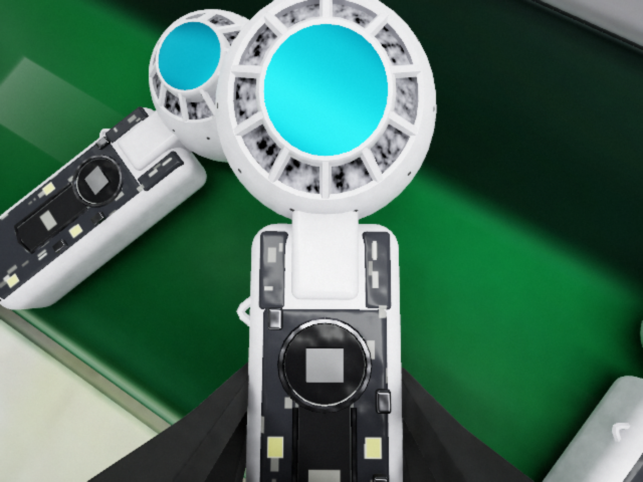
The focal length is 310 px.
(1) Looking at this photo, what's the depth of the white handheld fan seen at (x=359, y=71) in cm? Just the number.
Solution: 6.8
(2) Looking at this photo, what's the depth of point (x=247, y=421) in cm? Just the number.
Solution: 8.9
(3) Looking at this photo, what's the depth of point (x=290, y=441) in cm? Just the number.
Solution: 8.3
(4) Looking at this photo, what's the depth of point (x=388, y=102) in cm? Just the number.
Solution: 7.0
